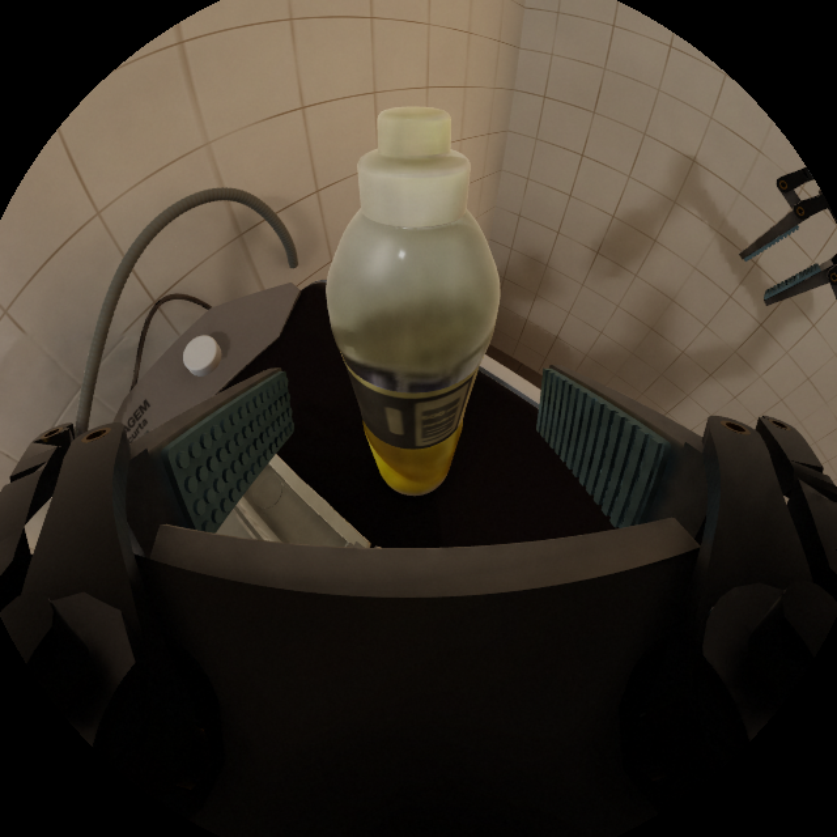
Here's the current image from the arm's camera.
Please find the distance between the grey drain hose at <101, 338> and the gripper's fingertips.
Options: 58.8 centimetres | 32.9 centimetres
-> 32.9 centimetres
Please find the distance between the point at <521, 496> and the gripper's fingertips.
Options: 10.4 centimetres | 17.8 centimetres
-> 17.8 centimetres
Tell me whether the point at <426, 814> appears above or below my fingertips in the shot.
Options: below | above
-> below
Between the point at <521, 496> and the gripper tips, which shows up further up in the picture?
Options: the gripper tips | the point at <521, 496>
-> the gripper tips
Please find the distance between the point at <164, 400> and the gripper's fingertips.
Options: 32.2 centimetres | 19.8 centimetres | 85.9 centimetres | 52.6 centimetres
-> 32.2 centimetres
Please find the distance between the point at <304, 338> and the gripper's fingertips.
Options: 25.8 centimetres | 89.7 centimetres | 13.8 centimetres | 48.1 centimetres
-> 25.8 centimetres
